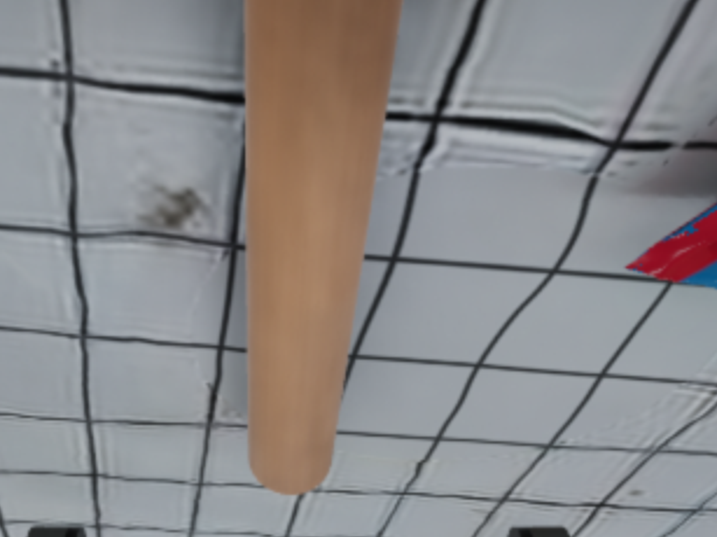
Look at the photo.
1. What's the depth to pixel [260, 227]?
0.197 m
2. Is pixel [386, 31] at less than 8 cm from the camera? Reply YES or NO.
NO
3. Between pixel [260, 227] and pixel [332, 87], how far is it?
0.044 m
